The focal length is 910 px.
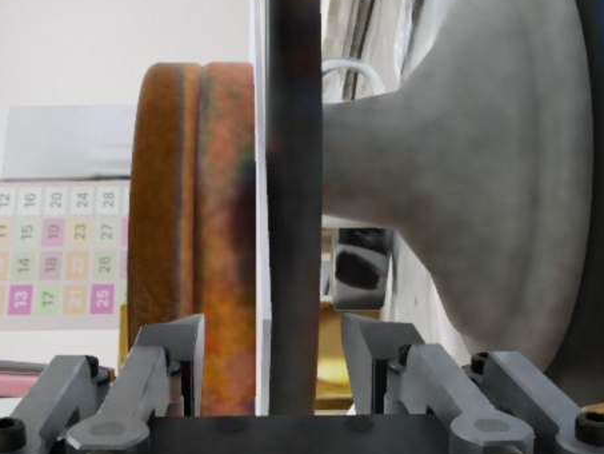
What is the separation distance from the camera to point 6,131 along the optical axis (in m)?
1.549

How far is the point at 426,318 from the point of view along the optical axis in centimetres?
59.3

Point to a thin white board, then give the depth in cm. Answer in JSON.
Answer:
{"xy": [263, 223], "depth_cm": 22.8}

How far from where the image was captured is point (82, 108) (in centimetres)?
156.8

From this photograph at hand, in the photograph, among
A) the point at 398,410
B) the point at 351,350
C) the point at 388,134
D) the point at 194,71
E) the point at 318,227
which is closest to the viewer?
the point at 398,410

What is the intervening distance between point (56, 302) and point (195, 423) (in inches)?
54.07

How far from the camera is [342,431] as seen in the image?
0.456 ft

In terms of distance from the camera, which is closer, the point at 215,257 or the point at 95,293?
the point at 215,257

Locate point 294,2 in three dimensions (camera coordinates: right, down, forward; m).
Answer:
(-0.002, -0.063, 0.256)

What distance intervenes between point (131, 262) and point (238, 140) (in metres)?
0.050

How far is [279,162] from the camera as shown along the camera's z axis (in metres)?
0.252

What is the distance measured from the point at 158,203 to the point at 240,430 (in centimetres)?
14.7

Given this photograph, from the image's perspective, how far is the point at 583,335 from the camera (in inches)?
12.76

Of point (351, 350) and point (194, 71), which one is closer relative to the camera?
point (351, 350)

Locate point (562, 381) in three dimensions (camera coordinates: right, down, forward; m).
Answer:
(0.096, 0.057, 0.346)

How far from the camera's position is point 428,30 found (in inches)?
22.78

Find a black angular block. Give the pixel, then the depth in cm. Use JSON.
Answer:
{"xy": [348, 255], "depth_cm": 71.6}

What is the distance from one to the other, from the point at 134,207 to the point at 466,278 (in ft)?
0.498

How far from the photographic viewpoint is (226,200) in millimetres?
276
